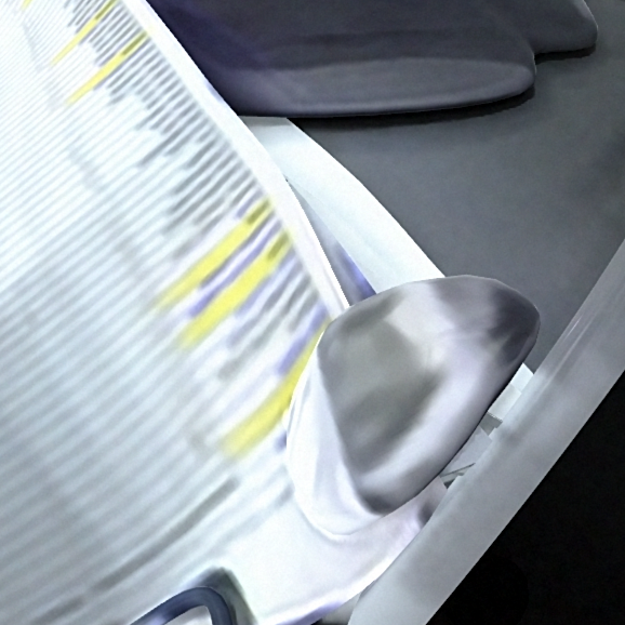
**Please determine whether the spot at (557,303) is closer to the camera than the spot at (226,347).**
no

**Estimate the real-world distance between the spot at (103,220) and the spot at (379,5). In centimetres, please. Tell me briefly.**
Around 13.6 centimeters.

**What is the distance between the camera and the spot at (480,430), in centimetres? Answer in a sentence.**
Its depth is about 7.3 centimeters.

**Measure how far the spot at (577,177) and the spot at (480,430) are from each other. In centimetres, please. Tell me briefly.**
Around 13.7 centimeters.

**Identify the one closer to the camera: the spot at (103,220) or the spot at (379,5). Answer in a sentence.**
The spot at (103,220) is nearer.

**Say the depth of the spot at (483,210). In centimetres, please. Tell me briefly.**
16.3 centimeters, roughly.

